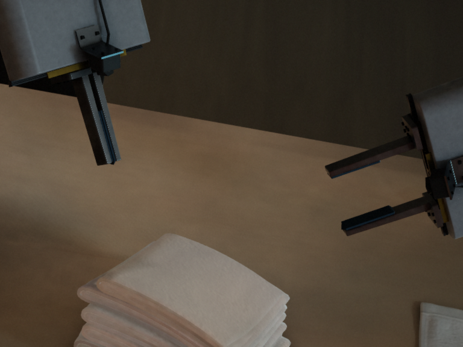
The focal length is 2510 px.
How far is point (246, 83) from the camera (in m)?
4.272
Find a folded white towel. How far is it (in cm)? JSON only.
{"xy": [231, 296], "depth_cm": 247.6}
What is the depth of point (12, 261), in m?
2.599
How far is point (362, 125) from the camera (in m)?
4.227
